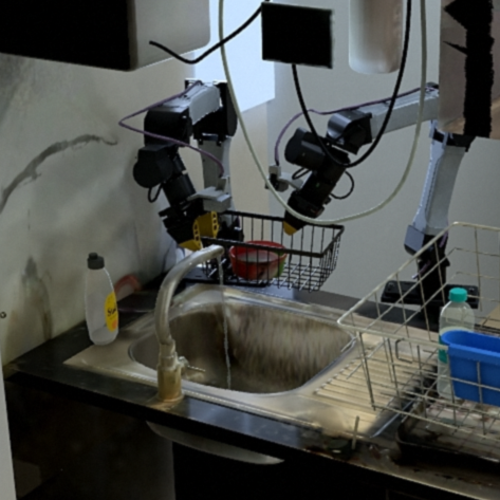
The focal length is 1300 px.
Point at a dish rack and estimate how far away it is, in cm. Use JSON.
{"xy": [434, 437], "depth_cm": 221.6}
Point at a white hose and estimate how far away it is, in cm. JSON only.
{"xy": [316, 222], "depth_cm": 206.9}
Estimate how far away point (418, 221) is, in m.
2.749
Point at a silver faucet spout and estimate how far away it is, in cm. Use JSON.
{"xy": [211, 251], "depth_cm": 238.2}
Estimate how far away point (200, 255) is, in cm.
235.5
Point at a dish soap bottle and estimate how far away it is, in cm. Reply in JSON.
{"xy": [99, 308], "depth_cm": 252.6}
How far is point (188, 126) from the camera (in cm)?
245.5
